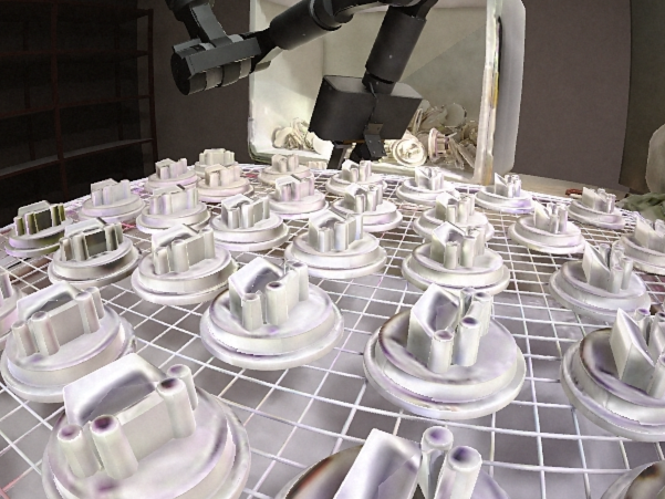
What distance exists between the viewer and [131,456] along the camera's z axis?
8.0 centimetres

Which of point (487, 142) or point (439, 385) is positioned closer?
point (439, 385)

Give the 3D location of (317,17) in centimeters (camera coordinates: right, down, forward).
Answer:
(-1.8, -29.5, 43.7)

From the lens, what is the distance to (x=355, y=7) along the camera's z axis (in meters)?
0.398

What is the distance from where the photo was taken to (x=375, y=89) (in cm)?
45.7

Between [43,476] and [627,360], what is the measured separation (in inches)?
7.57

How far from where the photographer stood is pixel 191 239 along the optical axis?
0.678 feet

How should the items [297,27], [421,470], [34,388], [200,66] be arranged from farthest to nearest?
[200,66]
[297,27]
[34,388]
[421,470]

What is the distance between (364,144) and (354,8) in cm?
17.7

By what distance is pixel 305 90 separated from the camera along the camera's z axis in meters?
1.030

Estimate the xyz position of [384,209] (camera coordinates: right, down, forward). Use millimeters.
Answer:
(43, -33, 318)

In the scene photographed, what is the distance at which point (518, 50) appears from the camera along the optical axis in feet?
2.267

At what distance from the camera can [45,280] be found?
12.63 inches

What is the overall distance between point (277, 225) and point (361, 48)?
34.93 inches

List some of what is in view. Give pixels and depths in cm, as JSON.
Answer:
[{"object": "white disc", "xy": [621, 359], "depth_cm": 11.4}]

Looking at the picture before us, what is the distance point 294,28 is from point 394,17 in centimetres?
14.6

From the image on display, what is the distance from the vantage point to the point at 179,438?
0.310 ft

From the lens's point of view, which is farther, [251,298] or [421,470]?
[251,298]
